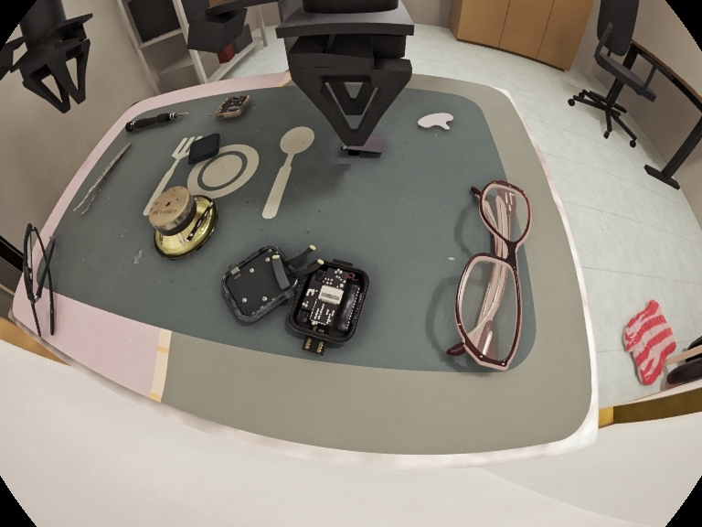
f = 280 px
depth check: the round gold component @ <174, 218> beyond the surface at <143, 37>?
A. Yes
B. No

B

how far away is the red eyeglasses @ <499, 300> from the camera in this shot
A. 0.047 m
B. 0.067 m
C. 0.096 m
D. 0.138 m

D

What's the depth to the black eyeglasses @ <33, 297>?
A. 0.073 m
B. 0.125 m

B

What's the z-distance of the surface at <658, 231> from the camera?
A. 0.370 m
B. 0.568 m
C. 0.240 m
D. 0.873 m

D

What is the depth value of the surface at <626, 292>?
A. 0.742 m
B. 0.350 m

A

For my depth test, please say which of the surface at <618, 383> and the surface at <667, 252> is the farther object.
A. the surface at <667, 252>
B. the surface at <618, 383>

A

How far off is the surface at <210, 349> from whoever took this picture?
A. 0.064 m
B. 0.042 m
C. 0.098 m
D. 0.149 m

D

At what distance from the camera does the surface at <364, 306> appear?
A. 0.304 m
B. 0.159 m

B

